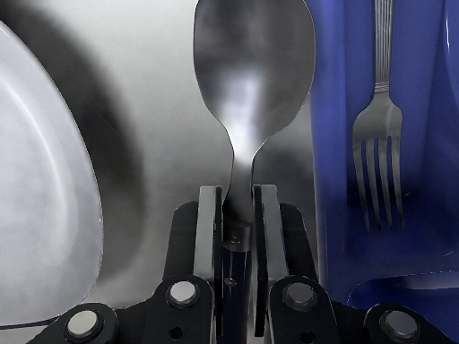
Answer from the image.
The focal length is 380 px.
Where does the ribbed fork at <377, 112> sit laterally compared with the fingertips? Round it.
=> The lateral shift required before the jaws line up with the ribbed fork at <377, 112> is 0.07 m to the right.
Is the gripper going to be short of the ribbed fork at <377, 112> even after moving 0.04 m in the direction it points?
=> yes
